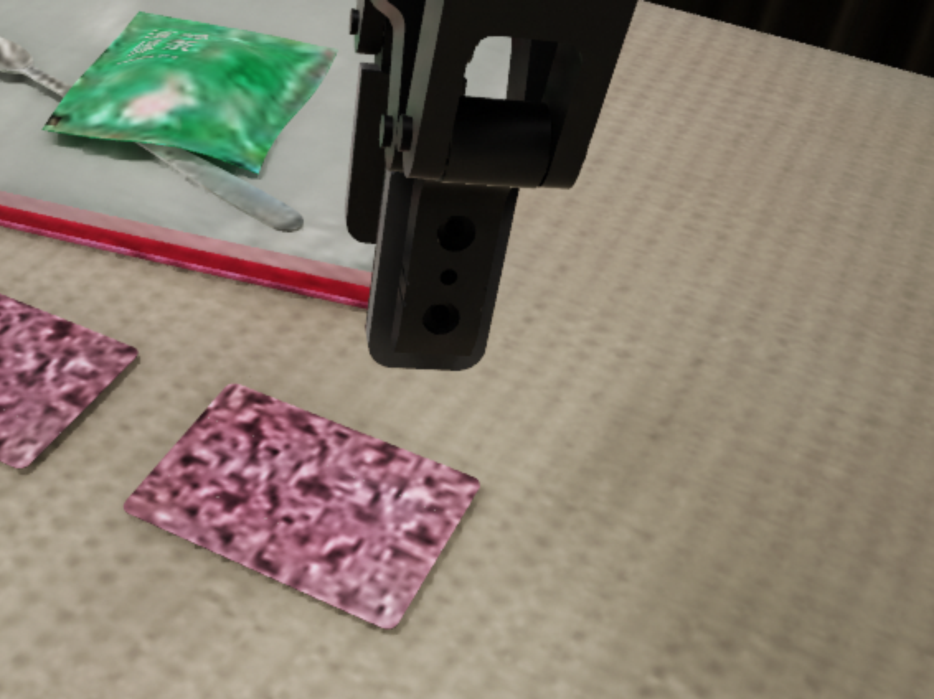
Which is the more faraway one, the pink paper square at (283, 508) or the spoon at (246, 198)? the spoon
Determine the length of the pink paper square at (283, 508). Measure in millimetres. 86 millimeters
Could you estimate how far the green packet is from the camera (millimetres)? 421 millimeters
